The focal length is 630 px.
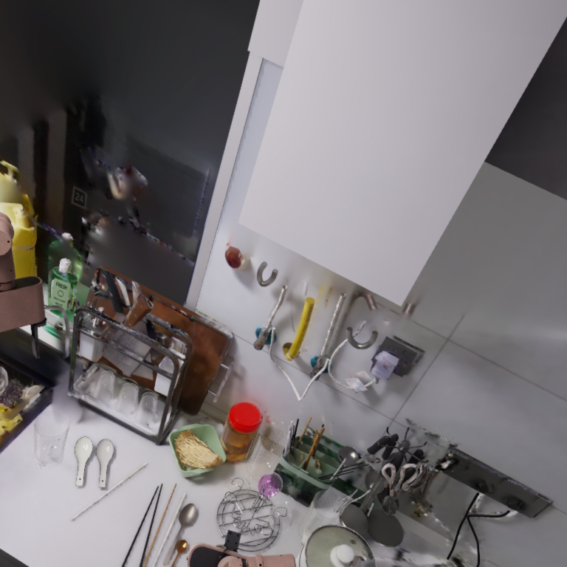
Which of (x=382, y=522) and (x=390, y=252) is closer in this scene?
(x=390, y=252)

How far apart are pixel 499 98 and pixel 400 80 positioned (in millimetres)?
138

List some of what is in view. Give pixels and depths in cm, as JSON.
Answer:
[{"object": "beige enoki mushrooms", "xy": [197, 452], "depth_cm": 157.5}, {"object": "yellow curved cylinder", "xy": [306, 317], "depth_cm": 132.6}, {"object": "clear cup", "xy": [49, 454], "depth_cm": 145.8}, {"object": "rack", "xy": [164, 382], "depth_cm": 149.7}, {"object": "clear container", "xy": [127, 390], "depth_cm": 162.8}, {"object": "dark grey utensil", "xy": [377, 525], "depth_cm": 155.9}]

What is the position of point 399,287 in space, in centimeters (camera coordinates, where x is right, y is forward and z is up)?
(20.1, 108.1, -0.7)

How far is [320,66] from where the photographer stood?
3.040ft

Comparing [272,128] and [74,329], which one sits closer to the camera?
[272,128]

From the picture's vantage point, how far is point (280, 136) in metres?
1.016

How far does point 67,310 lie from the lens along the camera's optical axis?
178.5 centimetres

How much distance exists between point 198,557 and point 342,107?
2.678 feet

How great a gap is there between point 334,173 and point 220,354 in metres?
0.679

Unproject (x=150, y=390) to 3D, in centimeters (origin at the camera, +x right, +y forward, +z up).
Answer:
(-34.9, 165.0, -28.1)

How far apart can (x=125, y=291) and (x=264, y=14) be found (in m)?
0.670

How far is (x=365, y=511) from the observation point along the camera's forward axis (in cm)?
159.8

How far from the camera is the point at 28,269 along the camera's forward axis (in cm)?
174.7

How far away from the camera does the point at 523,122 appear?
100.2 cm

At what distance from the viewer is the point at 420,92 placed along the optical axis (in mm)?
890

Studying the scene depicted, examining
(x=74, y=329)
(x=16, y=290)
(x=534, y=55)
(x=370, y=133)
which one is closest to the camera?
(x=534, y=55)

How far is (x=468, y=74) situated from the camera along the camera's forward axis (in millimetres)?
852
